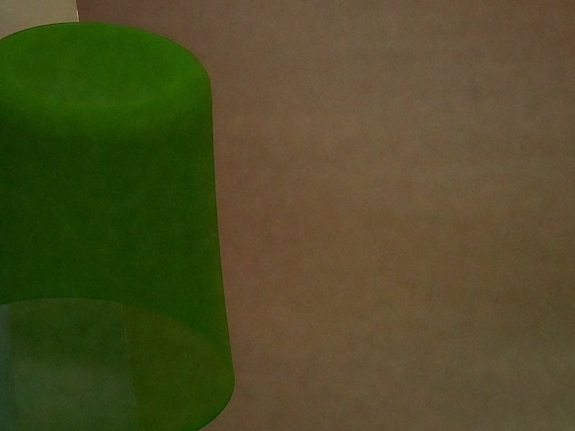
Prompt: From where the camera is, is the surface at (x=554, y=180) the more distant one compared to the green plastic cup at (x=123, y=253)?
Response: yes

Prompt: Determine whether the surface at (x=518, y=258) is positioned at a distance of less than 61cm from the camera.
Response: no

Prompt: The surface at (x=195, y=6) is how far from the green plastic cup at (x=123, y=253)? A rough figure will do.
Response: 40cm

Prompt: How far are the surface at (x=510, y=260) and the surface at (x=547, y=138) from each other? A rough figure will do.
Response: 9cm

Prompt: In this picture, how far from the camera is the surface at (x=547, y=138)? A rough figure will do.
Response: 120cm

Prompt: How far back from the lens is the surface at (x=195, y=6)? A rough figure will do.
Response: 127cm

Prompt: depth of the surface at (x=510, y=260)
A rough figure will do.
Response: 113cm

